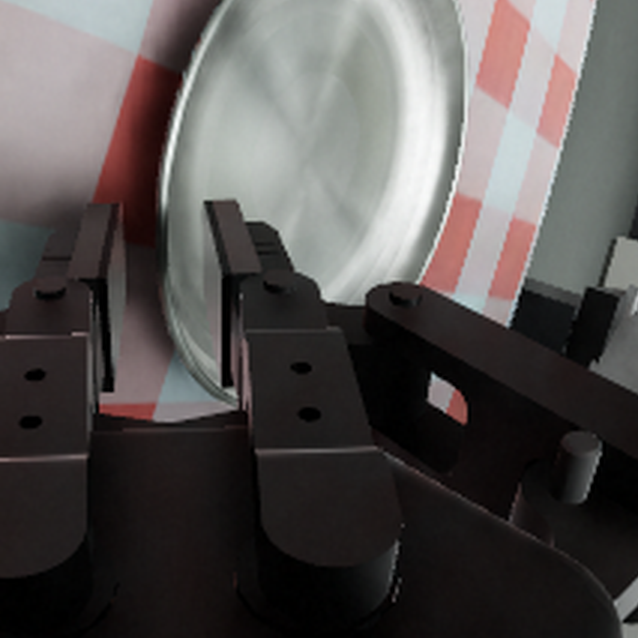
Which has the larger distance to the camera, point [378, 462] or point [301, 259]?
(a) point [301, 259]
(b) point [378, 462]
a

is point [330, 1] nearer to camera compared to point [420, 25]
(a) No
(b) Yes
b

Work out how far point [10, 166] is from the camera's viewpoint.
(a) 141 millimeters
(b) 85 millimeters
a

Give me the depth of point [339, 420].
(a) 149 millimeters
(b) 494 millimeters
(c) 272 millimeters
(d) 82 millimeters
d

